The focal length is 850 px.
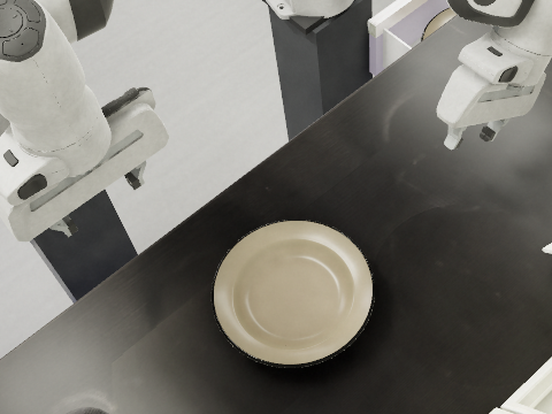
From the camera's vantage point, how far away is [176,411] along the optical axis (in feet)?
3.813

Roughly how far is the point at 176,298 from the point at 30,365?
0.227 metres

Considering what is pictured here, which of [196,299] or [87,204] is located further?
[87,204]

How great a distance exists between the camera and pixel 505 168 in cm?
131.4

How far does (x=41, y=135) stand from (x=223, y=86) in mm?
1680

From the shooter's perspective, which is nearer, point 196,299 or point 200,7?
point 196,299

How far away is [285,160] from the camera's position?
53.75 inches

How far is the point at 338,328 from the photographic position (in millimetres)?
1154

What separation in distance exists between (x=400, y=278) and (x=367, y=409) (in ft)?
0.666

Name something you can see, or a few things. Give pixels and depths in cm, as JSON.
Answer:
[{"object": "beige circular plate", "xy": [305, 305], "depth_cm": 119.6}]

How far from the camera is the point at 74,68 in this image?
779 millimetres

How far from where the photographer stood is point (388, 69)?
4.737 ft

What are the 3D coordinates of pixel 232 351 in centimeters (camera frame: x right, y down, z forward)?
(-6.1, 20.4, 120.0)

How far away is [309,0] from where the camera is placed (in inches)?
59.33

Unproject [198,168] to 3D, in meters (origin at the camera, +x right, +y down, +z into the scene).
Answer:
(-0.212, -0.105, 2.315)

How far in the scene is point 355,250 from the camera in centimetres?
120.4

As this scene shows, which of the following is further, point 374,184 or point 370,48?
point 370,48

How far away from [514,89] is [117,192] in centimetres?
139.5
